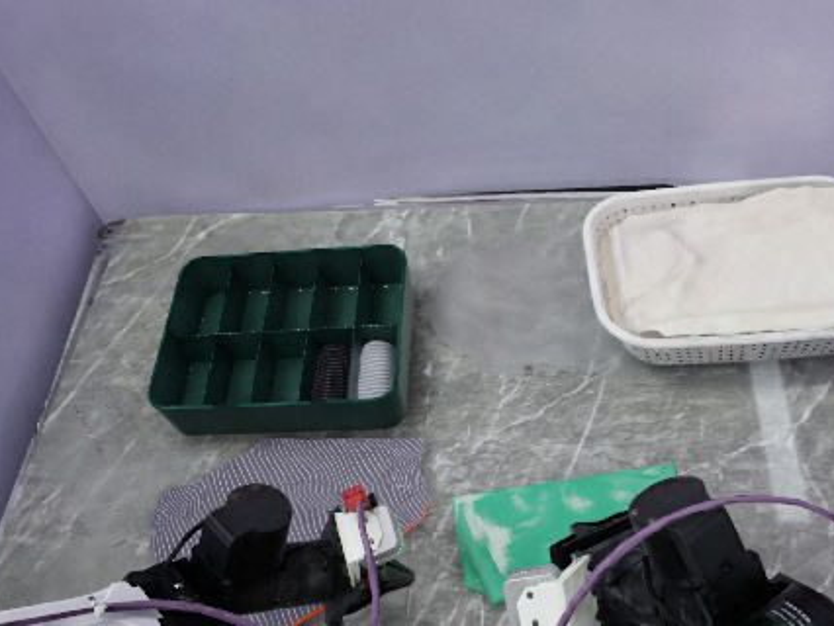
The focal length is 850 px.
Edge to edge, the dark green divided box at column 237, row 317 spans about 32.1 cm.
